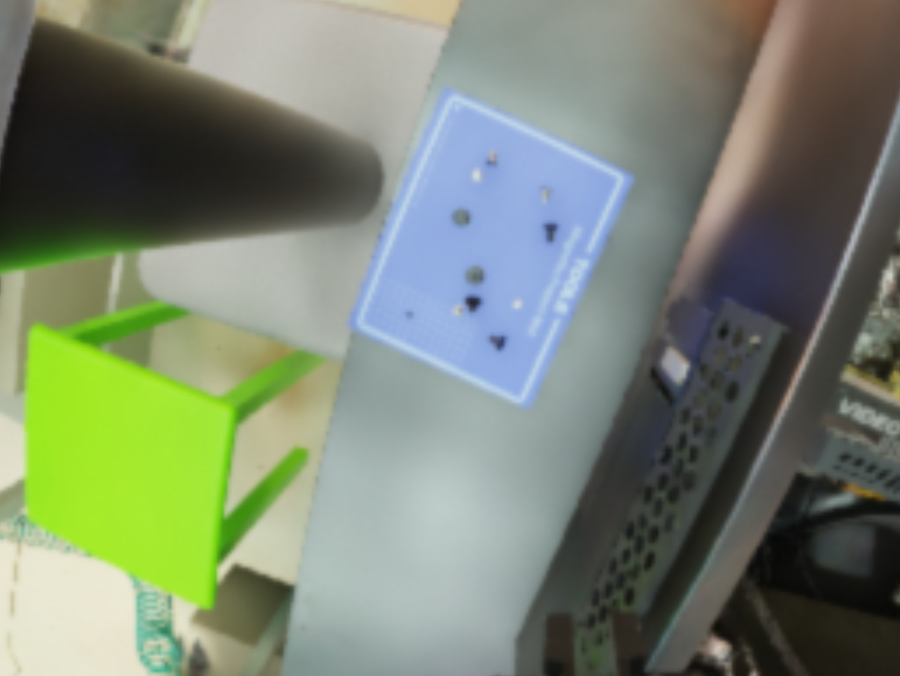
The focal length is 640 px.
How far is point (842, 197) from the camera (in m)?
0.168
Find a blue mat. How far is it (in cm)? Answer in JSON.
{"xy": [428, 260], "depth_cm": 33.7}
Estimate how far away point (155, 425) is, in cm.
67.9
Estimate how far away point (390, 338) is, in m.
0.347
